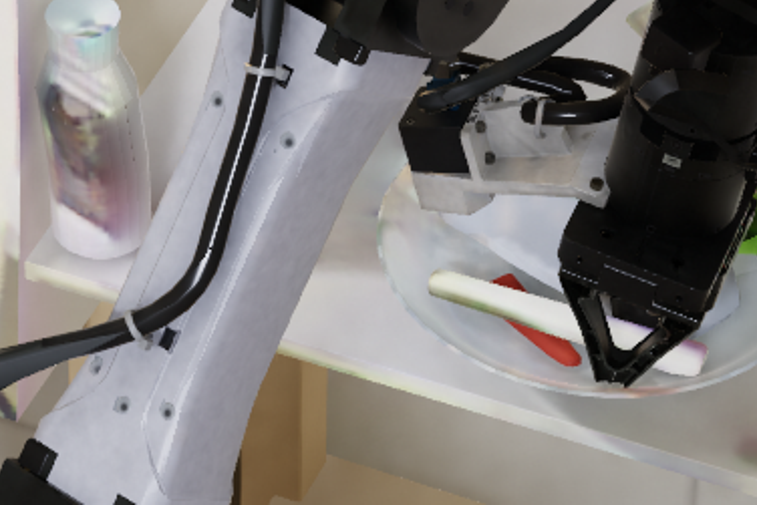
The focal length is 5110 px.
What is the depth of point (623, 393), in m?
2.12
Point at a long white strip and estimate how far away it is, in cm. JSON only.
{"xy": [554, 316], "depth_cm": 216.7}
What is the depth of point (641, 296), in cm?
207.2
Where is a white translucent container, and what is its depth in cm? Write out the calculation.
Pixel: (85, 182)
Endpoints: (48, 163), (147, 150)
Size in the image = √((147 - 48)² + (163 - 150)²) = 100 px
Real size ≈ 4.3 cm
Depth = focal length × real size / size in the image = 5110 × 4.3 / 100 = 219.7 cm
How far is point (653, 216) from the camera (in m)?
2.07
